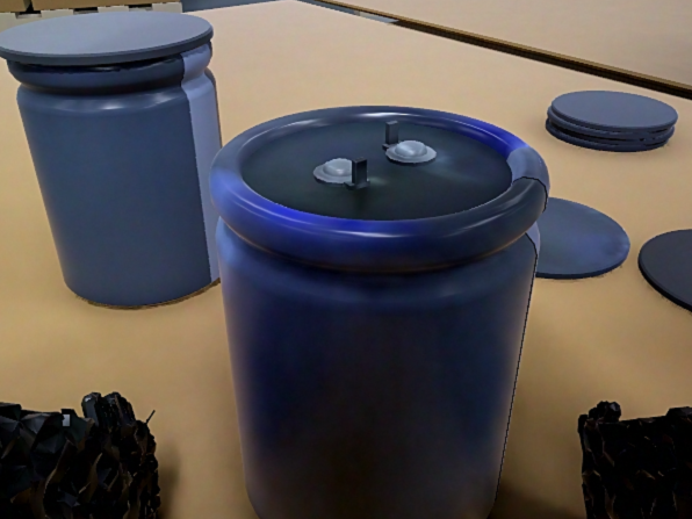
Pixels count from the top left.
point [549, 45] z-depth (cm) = 33.8
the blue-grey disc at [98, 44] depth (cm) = 11.3
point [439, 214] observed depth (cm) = 6.4
